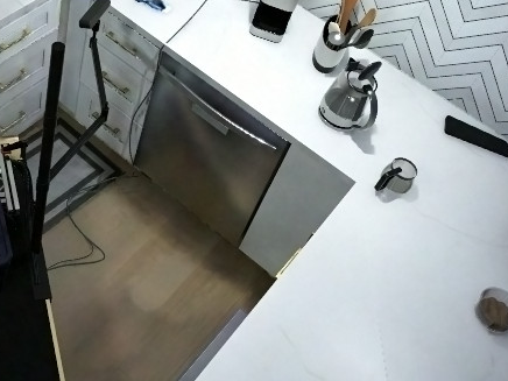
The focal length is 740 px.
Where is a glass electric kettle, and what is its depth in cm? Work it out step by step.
Location: (353, 80)
Endpoints: (345, 127), (356, 60)
Size in pixels = √((356 − 345)² + (127 − 60)²) = 68 px
Actual size ≈ 24.7 cm
Depth = focal length × actual size ÷ size in pixels = 740 × 24.7 ÷ 68 = 268.8 cm
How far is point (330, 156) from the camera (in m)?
2.597
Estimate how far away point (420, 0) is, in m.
2.754
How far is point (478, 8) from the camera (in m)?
2.622
